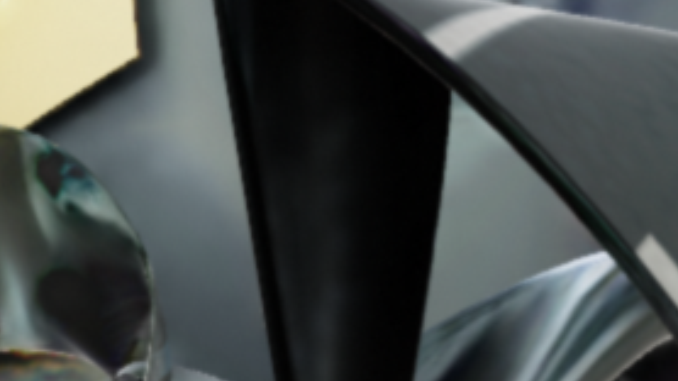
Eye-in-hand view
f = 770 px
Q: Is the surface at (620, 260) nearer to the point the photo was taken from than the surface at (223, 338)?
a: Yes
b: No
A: a
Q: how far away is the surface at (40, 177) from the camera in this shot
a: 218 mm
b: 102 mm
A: a
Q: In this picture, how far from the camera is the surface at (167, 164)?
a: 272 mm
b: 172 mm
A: a
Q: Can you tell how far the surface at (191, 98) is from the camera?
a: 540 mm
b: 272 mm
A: b
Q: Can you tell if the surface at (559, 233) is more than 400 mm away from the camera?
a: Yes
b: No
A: b
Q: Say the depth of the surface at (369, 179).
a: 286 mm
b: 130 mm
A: b
